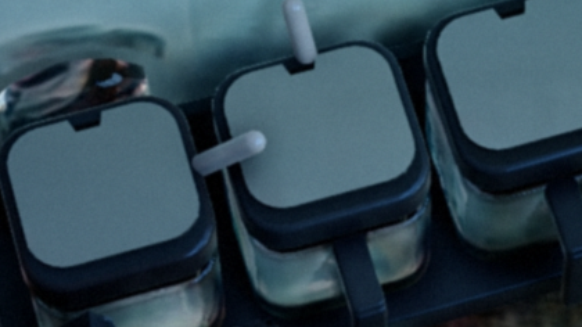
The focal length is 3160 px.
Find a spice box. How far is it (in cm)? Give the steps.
Pixel: (554, 75)
Endpoints: (501, 0), (581, 303)
Span in the image = sqrt((581 - 501)^2 + (303 - 0)^2) = 313 px
True span: about 12.8 cm
Distance from the camera = focal length * true span / span in the image = 3160 * 12.8 / 313 = 129.2 cm
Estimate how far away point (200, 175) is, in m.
1.249
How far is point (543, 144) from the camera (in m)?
1.258
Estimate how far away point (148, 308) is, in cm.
125.2
